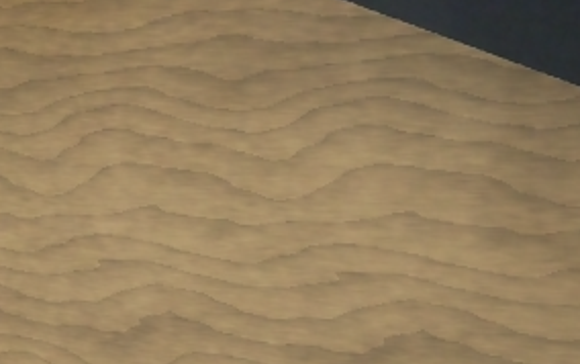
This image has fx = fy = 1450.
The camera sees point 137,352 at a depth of 0.341 m.
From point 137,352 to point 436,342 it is 0.078 m.
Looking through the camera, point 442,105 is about 0.281 m away.
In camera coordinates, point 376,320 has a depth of 0.304 m.
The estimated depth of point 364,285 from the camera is 0.303 m.
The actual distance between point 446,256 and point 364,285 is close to 0.021 m.
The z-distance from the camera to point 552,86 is 0.269 m.
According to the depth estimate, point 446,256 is 0.291 m from the camera.
